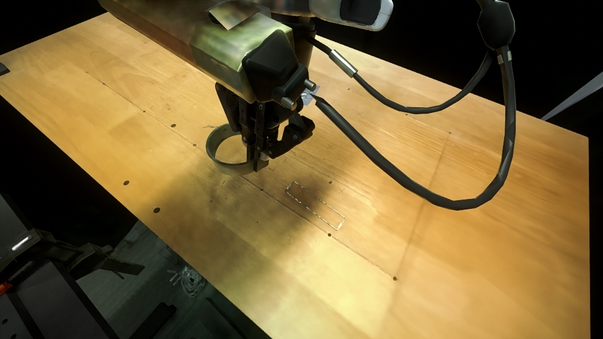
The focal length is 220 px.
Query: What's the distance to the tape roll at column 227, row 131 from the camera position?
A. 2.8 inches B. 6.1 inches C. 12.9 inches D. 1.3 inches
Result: C
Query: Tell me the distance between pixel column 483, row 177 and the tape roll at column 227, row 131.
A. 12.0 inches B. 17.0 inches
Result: B
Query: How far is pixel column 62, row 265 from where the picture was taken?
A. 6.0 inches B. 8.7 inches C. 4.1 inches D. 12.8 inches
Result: D
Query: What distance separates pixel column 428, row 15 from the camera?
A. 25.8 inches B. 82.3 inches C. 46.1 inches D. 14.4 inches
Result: A
